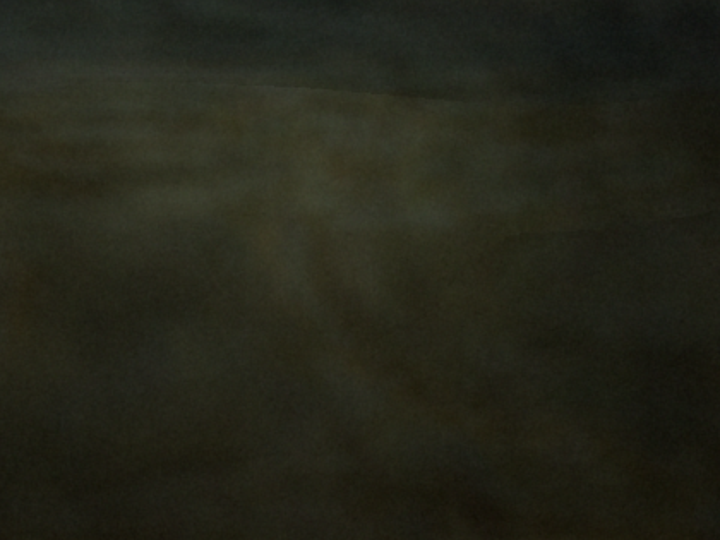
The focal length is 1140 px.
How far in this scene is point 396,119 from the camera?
0.146 ft

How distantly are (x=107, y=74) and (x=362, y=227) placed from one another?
1.1 centimetres

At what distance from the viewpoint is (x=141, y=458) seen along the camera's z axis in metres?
0.041

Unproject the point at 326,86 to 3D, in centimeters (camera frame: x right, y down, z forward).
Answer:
(-0.1, -0.7, 4.3)

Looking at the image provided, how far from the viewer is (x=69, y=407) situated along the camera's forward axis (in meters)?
0.040

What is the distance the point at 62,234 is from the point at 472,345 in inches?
0.65

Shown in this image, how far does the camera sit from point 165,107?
0.132ft

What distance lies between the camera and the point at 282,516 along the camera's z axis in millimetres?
42

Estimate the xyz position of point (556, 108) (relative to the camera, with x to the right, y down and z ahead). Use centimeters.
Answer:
(0.8, -0.7, 4.9)

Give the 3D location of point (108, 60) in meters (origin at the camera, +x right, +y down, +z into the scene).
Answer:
(-0.009, -0.007, 0.040)

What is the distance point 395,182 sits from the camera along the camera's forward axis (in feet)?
0.148

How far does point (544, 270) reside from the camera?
0.048 metres

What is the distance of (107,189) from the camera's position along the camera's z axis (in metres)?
0.040

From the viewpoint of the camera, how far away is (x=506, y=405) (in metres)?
0.046
